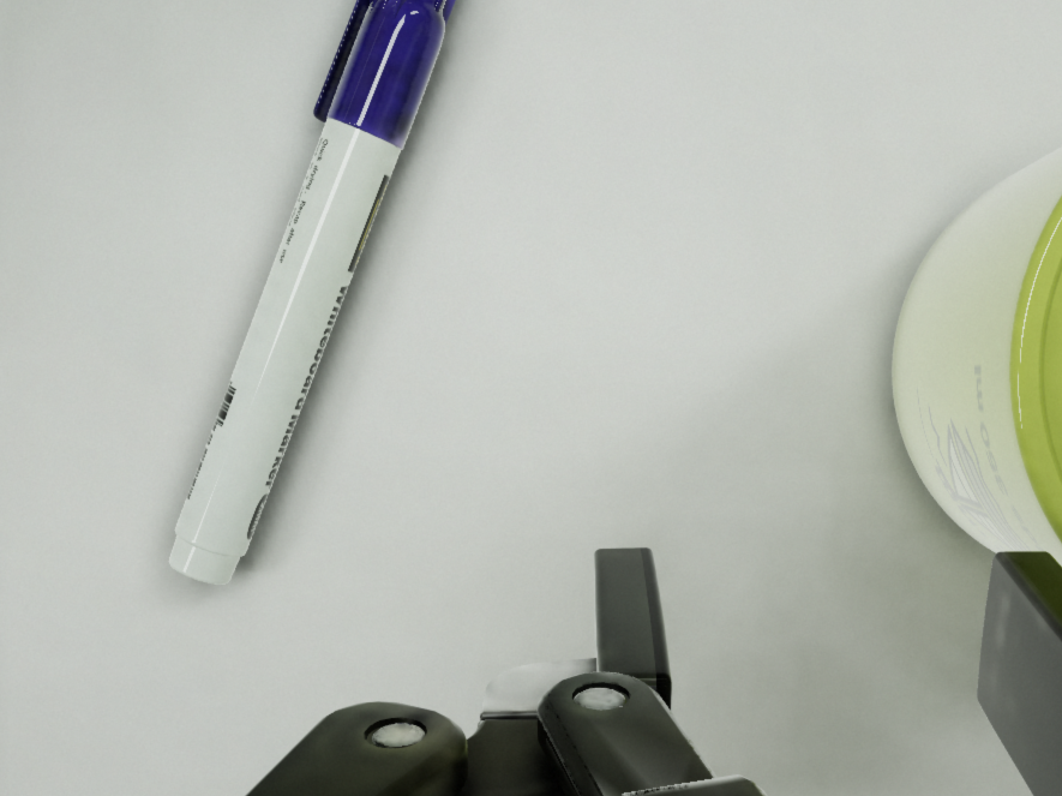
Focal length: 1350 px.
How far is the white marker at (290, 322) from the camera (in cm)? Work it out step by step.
Real span ≈ 9.3 cm
Endpoints: (193, 578), (364, 132)
Apparent span = √((364 - 193)² + (578 - 132)²) = 478 px
Depth = focal length · real span / apparent span = 1350 · 9.3 / 478 = 26.3 cm
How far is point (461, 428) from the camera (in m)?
0.277
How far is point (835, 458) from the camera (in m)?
0.274
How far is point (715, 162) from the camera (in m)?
0.270
